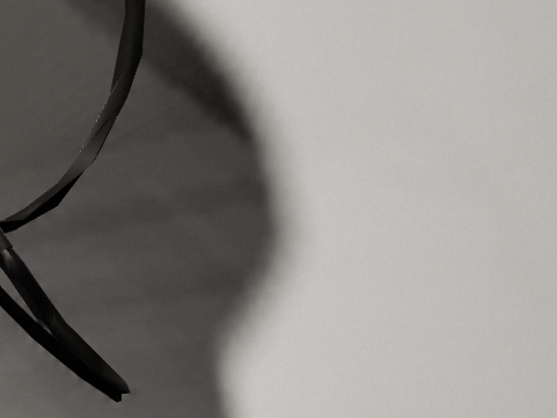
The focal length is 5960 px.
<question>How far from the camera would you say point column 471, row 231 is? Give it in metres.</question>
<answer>1.74 metres</answer>
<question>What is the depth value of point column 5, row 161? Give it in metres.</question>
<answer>1.73 metres</answer>
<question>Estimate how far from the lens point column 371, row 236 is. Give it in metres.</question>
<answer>1.74 metres</answer>
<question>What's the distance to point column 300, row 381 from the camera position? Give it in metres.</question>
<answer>1.72 metres</answer>
